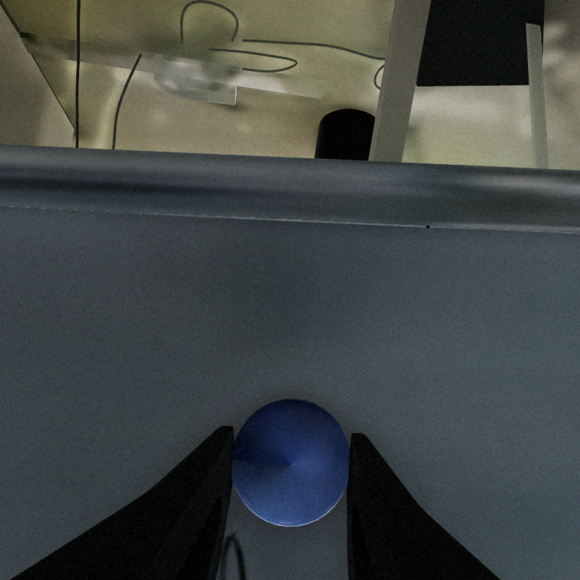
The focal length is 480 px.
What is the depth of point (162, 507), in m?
0.071
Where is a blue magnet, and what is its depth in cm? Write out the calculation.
Position in the image: (284, 460)
Endpoints: (287, 526), (293, 399)
Apparent size = √((293 - 287)² + (526 - 399)²) = 127 px
Physical size ≈ 2.7 cm
Distance from the camera = focal length · physical size / apparent size = 480 · 2.7 / 127 = 10.2 cm
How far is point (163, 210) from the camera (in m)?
0.137
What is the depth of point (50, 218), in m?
0.139
